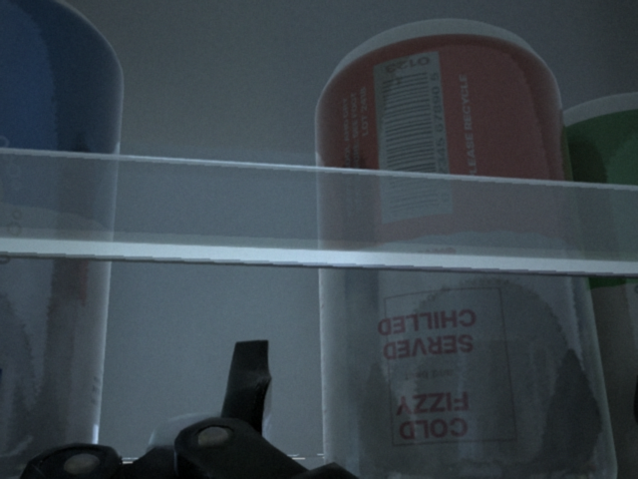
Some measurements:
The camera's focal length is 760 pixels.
- fingertips to the surface at (628, 303) (m): 0.060
- fingertips to the surface at (607, 379) (m): 0.054
- fingertips to the surface at (630, 353) (m): 0.057
